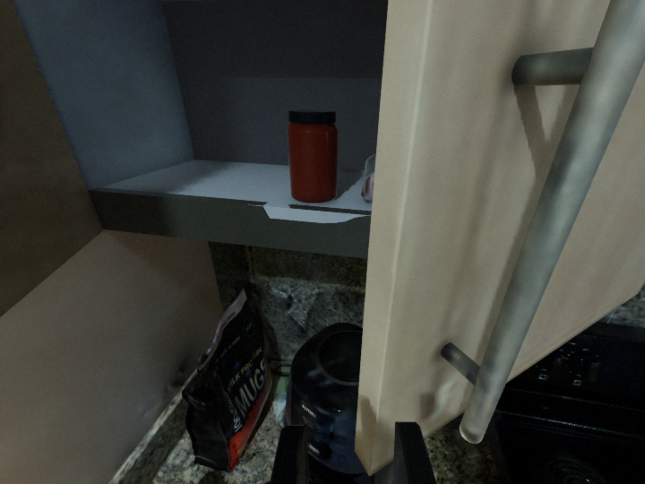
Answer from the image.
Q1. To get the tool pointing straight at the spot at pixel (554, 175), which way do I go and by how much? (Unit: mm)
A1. Jog 64 mm to the right and 82 mm up.

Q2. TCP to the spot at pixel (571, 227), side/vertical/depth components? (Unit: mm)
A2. It's 73 mm to the right, 65 mm up and 21 mm forward.

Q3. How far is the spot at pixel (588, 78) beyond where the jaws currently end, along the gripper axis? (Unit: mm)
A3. 14 mm in the pointing direction.

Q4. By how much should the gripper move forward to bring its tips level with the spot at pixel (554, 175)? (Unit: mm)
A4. Around 20 mm to go.

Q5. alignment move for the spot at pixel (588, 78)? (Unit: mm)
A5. About 65 mm to the right and 107 mm up.

